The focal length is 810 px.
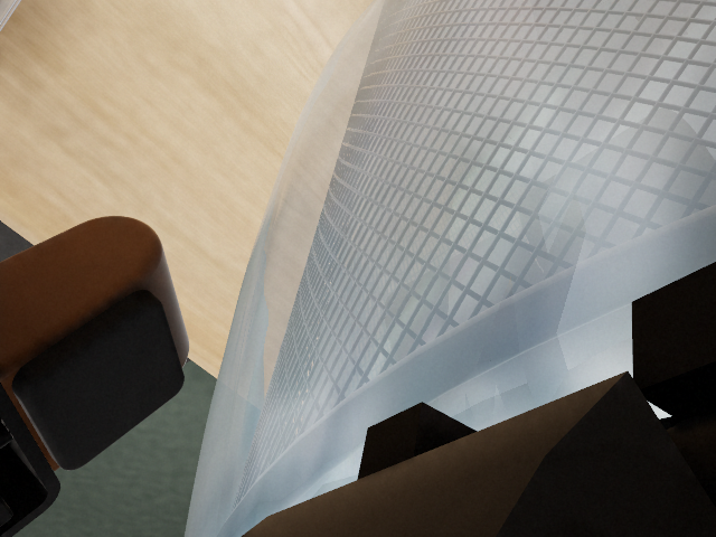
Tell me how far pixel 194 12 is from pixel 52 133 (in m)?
0.098

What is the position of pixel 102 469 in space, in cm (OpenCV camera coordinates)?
(-52.6, 41.3, 166.8)

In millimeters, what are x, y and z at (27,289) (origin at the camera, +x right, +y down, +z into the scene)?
(-44, 3, 107)

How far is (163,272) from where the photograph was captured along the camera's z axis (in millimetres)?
113

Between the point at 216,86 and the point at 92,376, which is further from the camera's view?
the point at 216,86

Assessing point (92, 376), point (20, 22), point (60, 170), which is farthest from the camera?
point (60, 170)

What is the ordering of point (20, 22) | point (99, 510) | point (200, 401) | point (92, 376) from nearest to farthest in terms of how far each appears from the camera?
point (92, 376), point (20, 22), point (200, 401), point (99, 510)

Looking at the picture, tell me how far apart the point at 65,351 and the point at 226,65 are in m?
0.271

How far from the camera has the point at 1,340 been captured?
0.331ft

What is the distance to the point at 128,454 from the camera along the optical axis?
162.8 cm

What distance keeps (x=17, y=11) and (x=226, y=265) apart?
6.24 inches

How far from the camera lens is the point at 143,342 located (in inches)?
4.33

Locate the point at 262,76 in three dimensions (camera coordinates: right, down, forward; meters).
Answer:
(-0.042, -0.084, 0.356)

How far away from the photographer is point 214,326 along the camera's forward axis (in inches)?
18.32

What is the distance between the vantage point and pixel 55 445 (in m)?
0.108

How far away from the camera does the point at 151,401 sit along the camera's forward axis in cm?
11.8

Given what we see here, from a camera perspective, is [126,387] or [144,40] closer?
[126,387]

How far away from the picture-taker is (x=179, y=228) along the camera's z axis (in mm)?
417

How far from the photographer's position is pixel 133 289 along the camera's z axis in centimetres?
10.8

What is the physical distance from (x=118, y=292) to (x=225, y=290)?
1.120 ft

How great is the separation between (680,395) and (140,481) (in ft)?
5.838

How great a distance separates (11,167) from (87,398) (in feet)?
1.068

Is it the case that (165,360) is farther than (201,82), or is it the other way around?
(201,82)
